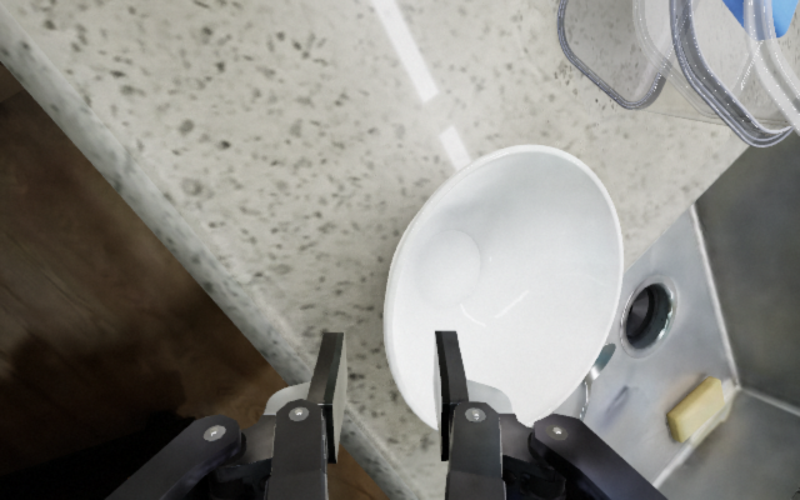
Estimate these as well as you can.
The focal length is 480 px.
Question: Report fingertip-to-surface at (25, 6) range. In centimetres, please. Return JSON.
Answer: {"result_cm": 16.6}

Question: Would you say the surface at (643, 219) is left or right of the gripper? Return JSON.
Answer: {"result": "right"}

Question: gripper pushed 3 cm where it points... still short of the surface at (298, 124)? Return JSON.
Answer: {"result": true}

Question: Sideways, where's the surface at (298, 124) compared to the fingertips, in centimetres? Return JSON. Positive means left.
Answer: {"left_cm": 4.1}

